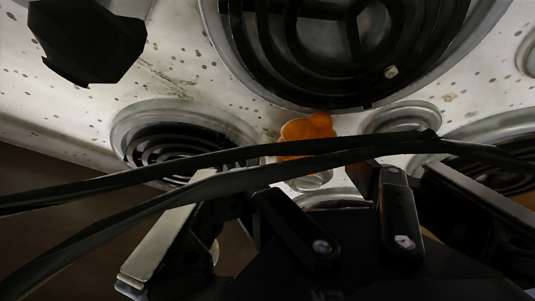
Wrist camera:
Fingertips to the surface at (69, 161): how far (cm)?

23.7

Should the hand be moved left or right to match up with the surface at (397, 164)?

right

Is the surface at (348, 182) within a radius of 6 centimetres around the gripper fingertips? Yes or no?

no

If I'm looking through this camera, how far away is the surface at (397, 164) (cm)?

22.4

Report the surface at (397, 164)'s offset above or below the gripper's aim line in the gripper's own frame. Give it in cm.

down 3.1

